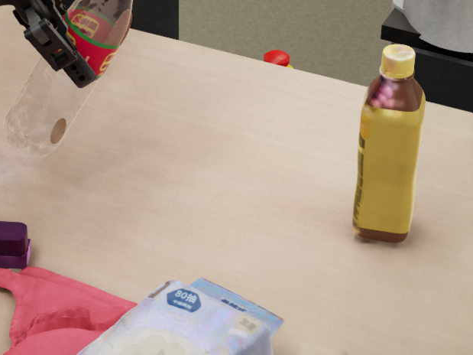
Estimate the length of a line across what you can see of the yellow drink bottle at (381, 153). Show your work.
Physical size ≈ 5.7 cm
Opposite edges: (357, 151), (417, 158)
Size in the image = sqrt((417 - 357)^2 + (158 - 151)^2) = 60 px
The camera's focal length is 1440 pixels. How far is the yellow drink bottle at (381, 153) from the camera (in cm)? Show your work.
Distance from the camera = focal length * physical size / size in the image = 1440 * 5.7 / 60 = 136.8 cm
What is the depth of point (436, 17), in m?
1.725
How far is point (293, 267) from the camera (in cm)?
142.5
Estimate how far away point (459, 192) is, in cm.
151.6
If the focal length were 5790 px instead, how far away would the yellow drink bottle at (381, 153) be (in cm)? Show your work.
Distance from the camera = focal length * physical size / size in the image = 5790 * 5.7 / 60 = 550.0 cm
